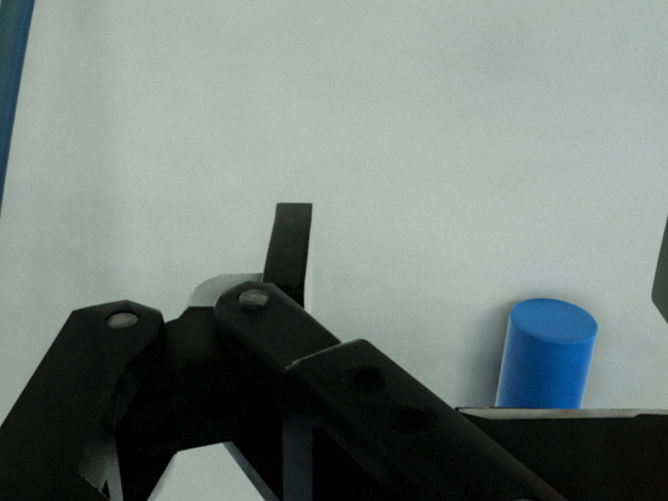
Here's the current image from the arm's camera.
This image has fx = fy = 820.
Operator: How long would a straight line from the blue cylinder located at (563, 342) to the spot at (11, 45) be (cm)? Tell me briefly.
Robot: About 18.6 centimetres, straight-line.
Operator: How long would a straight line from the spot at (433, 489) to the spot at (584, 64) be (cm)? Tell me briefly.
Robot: About 20.4 centimetres, straight-line.
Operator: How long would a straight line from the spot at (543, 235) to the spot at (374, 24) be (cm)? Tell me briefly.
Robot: About 9.3 centimetres, straight-line.
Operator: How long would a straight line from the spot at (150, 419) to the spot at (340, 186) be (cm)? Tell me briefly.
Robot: About 16.4 centimetres, straight-line.
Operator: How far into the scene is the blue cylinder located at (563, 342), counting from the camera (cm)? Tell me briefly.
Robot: 26.5 centimetres or so.
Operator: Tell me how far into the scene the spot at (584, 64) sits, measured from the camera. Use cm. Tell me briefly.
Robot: Somewhere near 25.5 centimetres.
